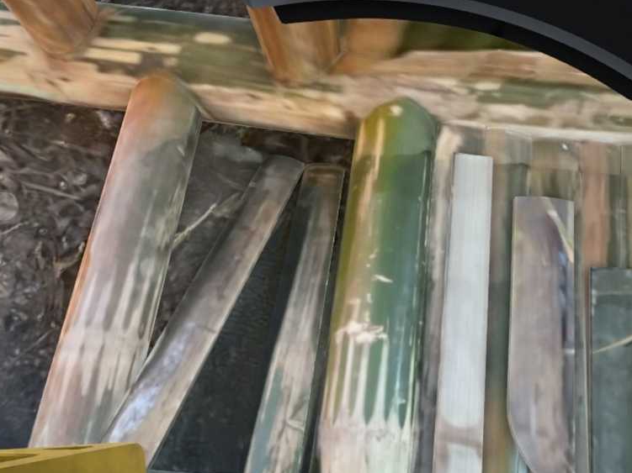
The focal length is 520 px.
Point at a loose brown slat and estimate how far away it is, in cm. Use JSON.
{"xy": [183, 354], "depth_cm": 46.3}
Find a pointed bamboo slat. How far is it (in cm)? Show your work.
Location: (545, 385)
Edges: (508, 355), (574, 355)
Size in pixels = 574 - 508 = 66 px
True size ~ 5.7 cm
Distance from the camera = focal length * true size / size in pixels = 520 * 5.7 / 66 = 44.9 cm
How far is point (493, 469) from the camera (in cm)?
43.8
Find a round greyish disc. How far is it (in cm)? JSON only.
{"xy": [5, 212], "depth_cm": 59.6}
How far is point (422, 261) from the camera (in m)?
0.485
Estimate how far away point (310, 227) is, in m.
0.552
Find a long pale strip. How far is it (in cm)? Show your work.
Location: (452, 408)
Edges: (441, 324), (487, 327)
Size in pixels = sqrt((487 - 441)**2 + (327 - 324)**2) = 46 px
True size ~ 4.1 cm
Distance from the camera = focal length * true size / size in pixels = 520 * 4.1 / 46 = 46.3 cm
